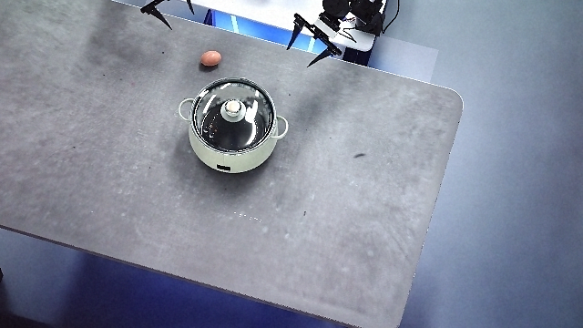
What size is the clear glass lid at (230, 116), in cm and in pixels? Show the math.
Real span ≈ 23.4 cm
Opposite edges: (190, 116), (276, 116)
Apparent span = 276 - 190 = 86 px
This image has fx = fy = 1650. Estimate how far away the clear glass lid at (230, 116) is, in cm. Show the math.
Distance = focal length × real span / apparent span = 1650 × 23.4 / 86 = 449.0 cm
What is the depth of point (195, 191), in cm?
457.4
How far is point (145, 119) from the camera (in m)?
4.67
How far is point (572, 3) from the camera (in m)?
5.73
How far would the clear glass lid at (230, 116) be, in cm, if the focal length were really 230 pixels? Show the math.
Distance = focal length × real span / apparent span = 230 × 23.4 / 86 = 62.6 cm
